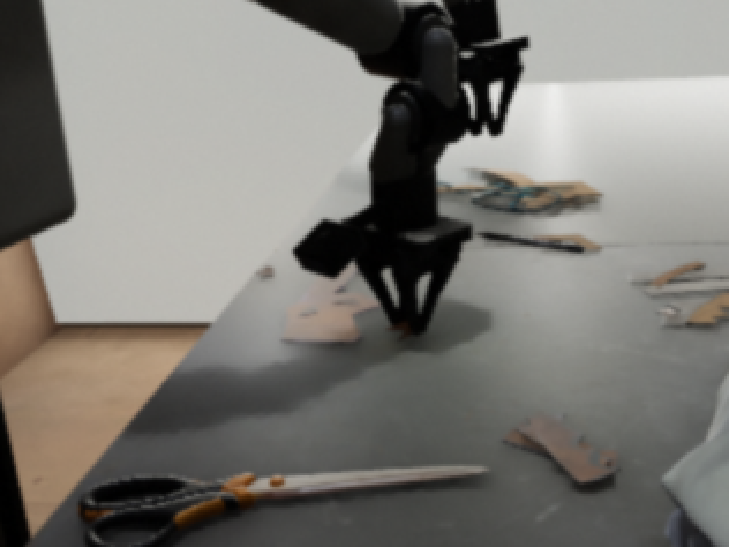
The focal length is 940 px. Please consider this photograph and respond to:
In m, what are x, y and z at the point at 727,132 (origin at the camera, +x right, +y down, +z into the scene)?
(0.626, -0.242, 1.587)

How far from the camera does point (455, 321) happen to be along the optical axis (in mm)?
870

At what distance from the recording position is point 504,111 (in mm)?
1004

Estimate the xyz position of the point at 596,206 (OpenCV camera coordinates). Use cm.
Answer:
(30.2, -8.7, 120.6)

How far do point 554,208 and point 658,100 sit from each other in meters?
0.864

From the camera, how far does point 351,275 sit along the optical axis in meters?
1.005

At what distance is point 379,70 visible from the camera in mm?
747

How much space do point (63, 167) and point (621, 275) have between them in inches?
22.13

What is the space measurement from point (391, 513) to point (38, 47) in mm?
552

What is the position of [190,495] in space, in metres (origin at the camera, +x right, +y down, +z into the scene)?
(-0.109, 0.139, 0.599)

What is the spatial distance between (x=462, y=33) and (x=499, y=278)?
256 mm

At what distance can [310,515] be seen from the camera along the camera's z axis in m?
0.589

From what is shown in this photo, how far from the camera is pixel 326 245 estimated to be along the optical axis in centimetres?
73.8

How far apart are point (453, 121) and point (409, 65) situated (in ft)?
0.181

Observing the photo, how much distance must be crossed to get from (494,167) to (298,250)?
2.514 ft

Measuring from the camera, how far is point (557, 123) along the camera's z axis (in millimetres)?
1767

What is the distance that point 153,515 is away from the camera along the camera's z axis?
0.584 m

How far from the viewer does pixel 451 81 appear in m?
0.725
